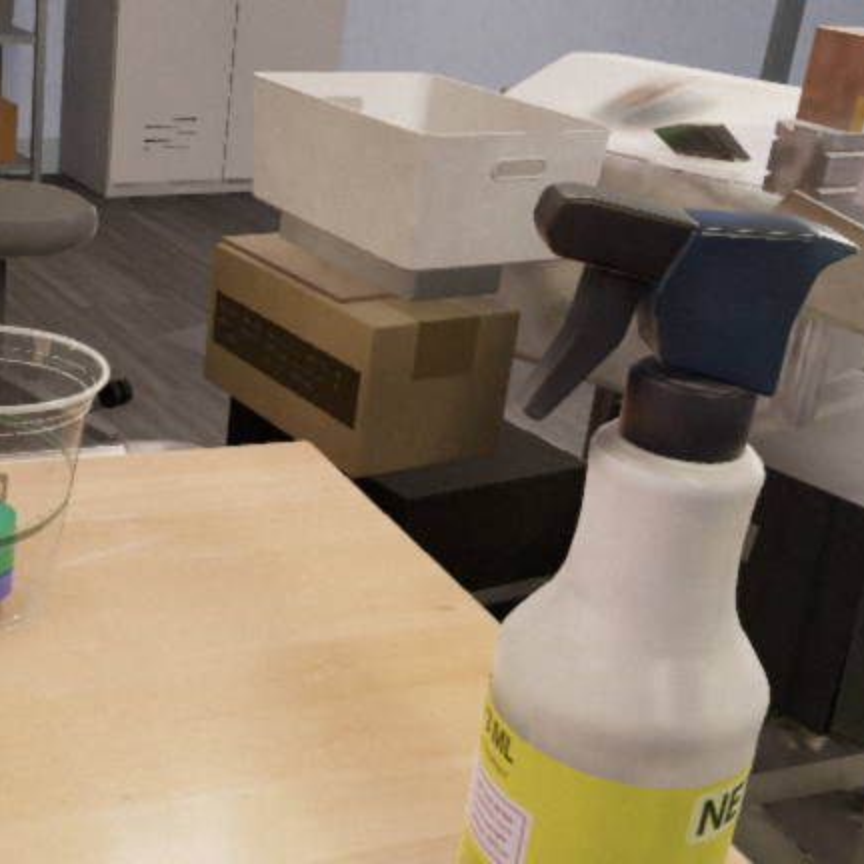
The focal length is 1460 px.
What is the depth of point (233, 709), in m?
0.555
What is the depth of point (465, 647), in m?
0.613
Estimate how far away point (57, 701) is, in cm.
55.0
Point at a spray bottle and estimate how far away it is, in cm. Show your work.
Pixel: (565, 737)
Endpoints: (498, 633), (767, 682)
Apparent size = sqrt((767 - 498)**2 + (682 - 633)**2) = 273 px
Real size ~ 6.6 cm
Distance = focal length * real size / apparent size = 1460 * 6.6 / 273 = 35.3 cm
